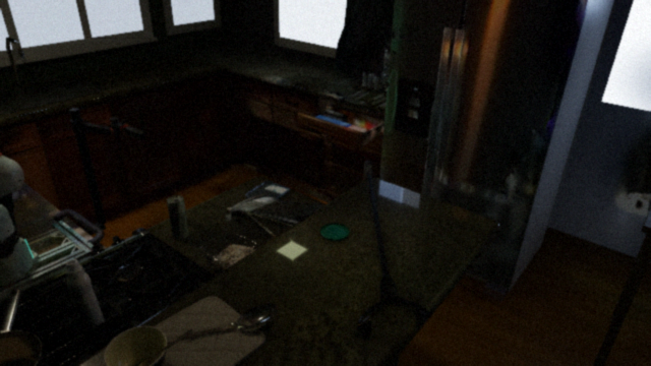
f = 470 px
**Question:** Which is further into the scene, the white oil spray bottle located at [76, 284] or point [377, 226]?
**Answer:** point [377, 226]

**Question:** When you look at this picture and think about how far things are from the camera, which would you say is nearer, the stove grate located at [140, 246] or point [17, 351]?
**Answer:** point [17, 351]

**Question:** Can you measure the white oil spray bottle located at [76, 284] to the metal spoon located at [264, 312] (cm)? Roughly is fine. Digits only.
**Answer:** 48

**Question:** Looking at this photo, would you say the metal spoon located at [264, 312] is nearer to the camera than point [432, 264]?
**Answer:** yes

**Question:** Along the viewing direction, how far away is point [73, 288] (cm)? Roughly is fine. Digits only.
**Answer:** 114

**Question:** If I drew a straight line from the stove grate located at [140, 246] to point [17, 351], how long would it be (cm)? Roughly is fine. Digits only.
**Answer:** 47

